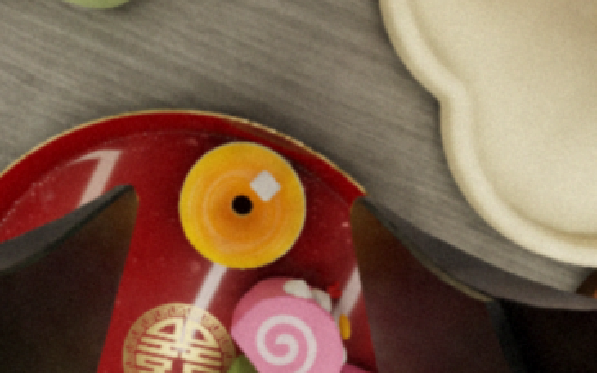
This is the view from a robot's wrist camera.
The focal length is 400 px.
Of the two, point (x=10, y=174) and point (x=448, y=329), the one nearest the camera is point (x=448, y=329).
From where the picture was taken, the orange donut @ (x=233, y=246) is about 20.5 cm away.
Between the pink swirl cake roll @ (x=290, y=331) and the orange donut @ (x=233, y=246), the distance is 5.3 cm.
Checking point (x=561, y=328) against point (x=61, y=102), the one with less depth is point (x=561, y=328).
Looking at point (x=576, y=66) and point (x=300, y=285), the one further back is point (x=576, y=66).
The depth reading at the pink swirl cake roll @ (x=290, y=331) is 21.2 cm.
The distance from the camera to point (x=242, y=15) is 23.7 cm.
